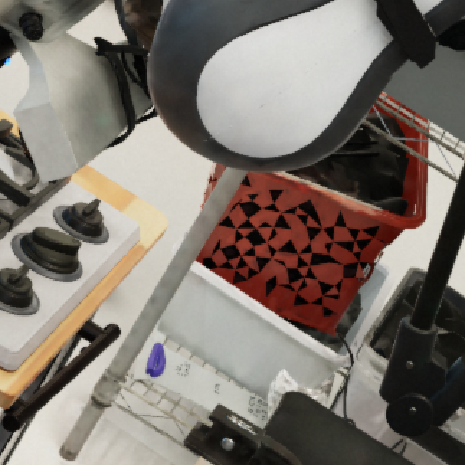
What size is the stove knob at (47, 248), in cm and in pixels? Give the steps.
Physical span ≈ 4.6 cm
Endpoints: (20, 239), (77, 258)
Span in pixels = sqrt((77 - 20)^2 + (258 - 239)^2) = 60 px
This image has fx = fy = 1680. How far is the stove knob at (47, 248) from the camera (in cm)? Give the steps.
Distance = focal length * physical span / span in pixels = 1680 * 4.6 / 60 = 128.8 cm
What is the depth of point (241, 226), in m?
2.187
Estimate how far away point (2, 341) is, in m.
1.182
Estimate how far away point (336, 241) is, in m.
2.181
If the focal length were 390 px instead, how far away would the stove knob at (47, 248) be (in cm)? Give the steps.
Distance = focal length * physical span / span in pixels = 390 * 4.6 / 60 = 29.9 cm
